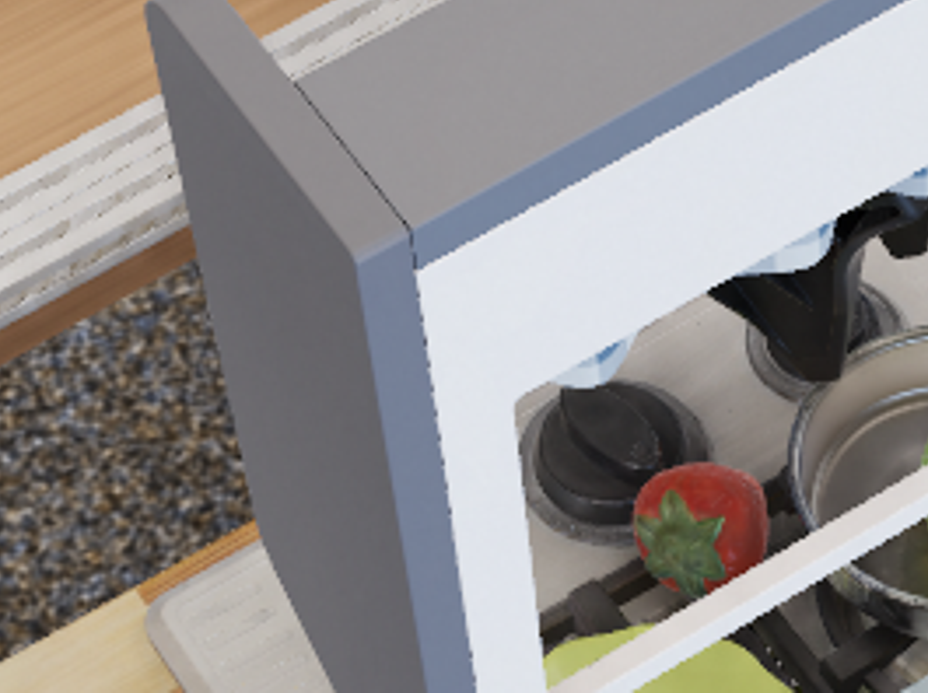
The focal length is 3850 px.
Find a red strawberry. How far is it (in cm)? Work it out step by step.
Position in the image: (688, 537)
Edge pixels: (634, 530), (766, 530)
Span in pixels = 766 − 634 = 132 px
True span ≈ 3.9 cm
Depth = focal length × true span ÷ span in pixels = 3850 × 3.9 ÷ 132 = 113.8 cm
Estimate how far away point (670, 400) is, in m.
1.19
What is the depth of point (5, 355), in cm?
126.7
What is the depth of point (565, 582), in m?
1.15
